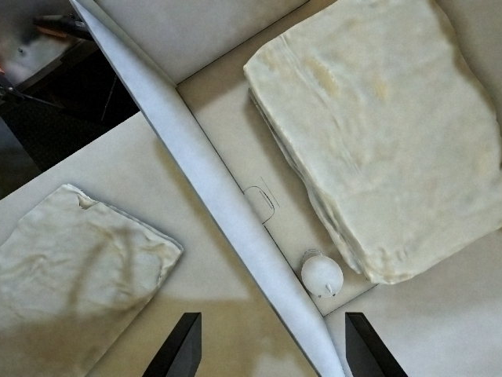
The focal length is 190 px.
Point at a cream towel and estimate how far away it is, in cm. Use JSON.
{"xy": [371, 87], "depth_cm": 19.8}
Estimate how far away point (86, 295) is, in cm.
25.6
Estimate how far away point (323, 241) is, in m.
0.27
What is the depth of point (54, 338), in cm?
26.1
